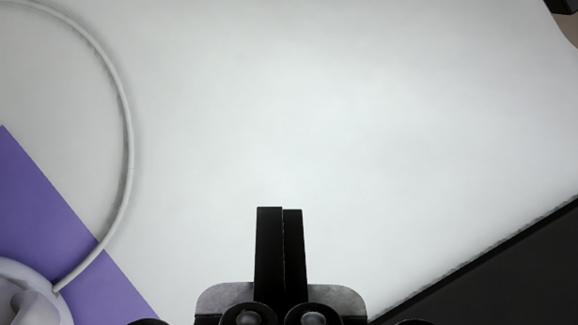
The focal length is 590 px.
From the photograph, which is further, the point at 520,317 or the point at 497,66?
the point at 520,317

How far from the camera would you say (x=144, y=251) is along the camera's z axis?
46.3cm

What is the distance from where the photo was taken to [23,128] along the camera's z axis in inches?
16.94

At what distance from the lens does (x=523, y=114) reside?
0.44 meters

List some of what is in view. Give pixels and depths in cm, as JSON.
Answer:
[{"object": "white power cord", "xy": [20, 0], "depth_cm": 39.9}]

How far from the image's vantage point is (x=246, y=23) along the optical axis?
416mm

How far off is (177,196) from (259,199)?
63mm

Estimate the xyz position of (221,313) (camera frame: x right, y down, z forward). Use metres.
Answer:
(-0.014, 0.031, 0.125)

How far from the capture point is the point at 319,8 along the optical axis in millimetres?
415

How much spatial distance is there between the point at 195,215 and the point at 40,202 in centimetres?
11.6

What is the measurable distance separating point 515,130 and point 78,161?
0.33m

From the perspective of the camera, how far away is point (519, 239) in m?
0.46

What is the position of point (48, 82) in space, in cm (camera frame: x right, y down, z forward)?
(-17.3, -5.8, 42.1)

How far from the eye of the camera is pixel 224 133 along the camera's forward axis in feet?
1.44

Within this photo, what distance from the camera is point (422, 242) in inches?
18.53

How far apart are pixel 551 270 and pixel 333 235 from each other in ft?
0.56

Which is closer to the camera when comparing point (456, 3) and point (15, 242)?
point (456, 3)
